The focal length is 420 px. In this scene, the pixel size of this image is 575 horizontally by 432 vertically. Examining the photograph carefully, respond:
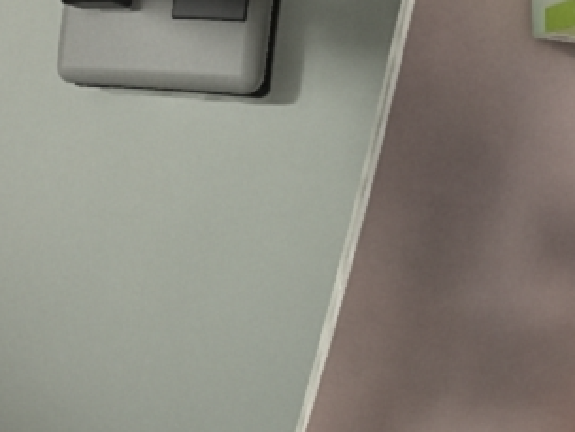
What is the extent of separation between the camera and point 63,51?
2.534 feet

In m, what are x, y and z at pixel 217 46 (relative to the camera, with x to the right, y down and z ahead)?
(-0.136, -0.315, 0.743)

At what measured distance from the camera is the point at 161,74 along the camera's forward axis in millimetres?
770

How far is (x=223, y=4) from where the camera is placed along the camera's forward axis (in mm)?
713

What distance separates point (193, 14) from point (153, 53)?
0.111m

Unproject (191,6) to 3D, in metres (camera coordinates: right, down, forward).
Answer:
(-0.190, -0.391, 0.719)

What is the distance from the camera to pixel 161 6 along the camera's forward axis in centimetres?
73.0

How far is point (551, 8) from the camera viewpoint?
0.166 metres

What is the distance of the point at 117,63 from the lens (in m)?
0.768

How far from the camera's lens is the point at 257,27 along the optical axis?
2.409 ft

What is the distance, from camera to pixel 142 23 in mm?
742

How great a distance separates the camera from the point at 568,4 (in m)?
0.149

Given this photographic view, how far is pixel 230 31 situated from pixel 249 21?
0.040 m

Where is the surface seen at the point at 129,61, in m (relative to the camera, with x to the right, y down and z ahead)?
(-0.322, -0.300, 0.765)
